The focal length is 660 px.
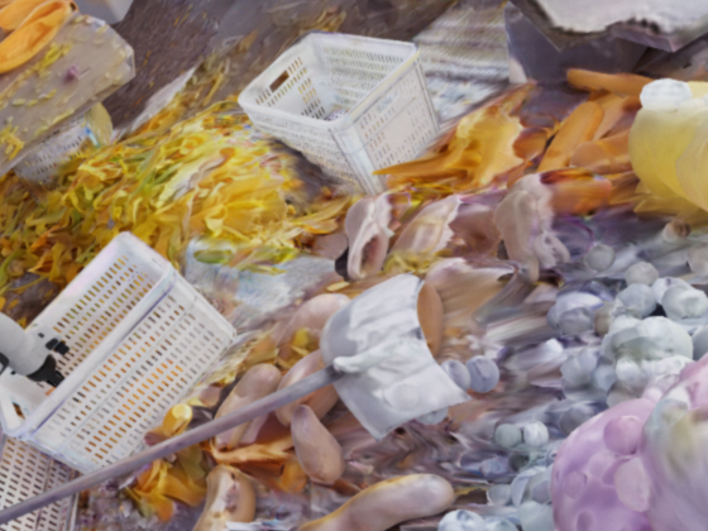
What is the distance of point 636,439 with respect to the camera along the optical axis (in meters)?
1.053

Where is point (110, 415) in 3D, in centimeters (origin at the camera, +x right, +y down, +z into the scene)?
(-57.9, 35.6, 154.5)

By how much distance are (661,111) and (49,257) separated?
6.245 ft

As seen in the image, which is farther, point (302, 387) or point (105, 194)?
point (105, 194)

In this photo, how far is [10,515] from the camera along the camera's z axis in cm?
131.8

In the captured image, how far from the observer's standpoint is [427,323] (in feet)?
5.177

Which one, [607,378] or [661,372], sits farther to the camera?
[607,378]

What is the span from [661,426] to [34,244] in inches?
82.28

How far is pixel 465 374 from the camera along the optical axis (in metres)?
1.369

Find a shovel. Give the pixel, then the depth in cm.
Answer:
[393,340], 139.6 cm

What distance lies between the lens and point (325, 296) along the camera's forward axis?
1648 millimetres

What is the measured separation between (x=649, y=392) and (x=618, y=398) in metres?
0.082

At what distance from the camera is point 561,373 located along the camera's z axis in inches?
55.98

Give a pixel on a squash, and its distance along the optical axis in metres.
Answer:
[415,498], 1.286 metres

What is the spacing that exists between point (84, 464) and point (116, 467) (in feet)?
0.873

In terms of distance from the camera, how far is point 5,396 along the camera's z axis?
5.264 feet

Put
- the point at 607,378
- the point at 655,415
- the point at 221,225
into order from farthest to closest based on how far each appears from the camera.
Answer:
the point at 221,225 > the point at 607,378 > the point at 655,415

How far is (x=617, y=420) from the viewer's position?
108.2 centimetres

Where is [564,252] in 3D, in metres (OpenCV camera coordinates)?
(0.506, -0.031, 1.616)

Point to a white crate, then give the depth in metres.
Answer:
[205,319], 1.625 metres
